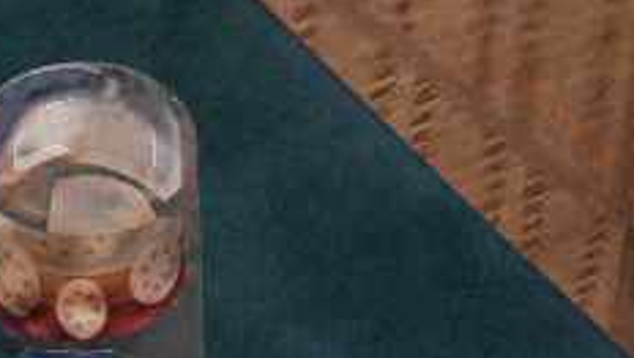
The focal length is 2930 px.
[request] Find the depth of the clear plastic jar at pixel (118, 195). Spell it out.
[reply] Six hundred sixty-five millimetres.
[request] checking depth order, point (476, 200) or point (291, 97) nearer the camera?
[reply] Point (291, 97).
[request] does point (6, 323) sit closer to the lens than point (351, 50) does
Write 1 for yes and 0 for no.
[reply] 1
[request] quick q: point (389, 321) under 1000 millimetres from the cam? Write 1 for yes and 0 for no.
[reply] 1
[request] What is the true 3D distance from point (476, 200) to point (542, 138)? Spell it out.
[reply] Forty-one millimetres.
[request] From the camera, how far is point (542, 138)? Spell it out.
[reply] One thousand two hundred ninety-six millimetres.
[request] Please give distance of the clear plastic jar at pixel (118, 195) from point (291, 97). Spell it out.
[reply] One hundred eighty-one millimetres.
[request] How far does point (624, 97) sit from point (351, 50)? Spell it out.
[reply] One hundred sixty-two millimetres.
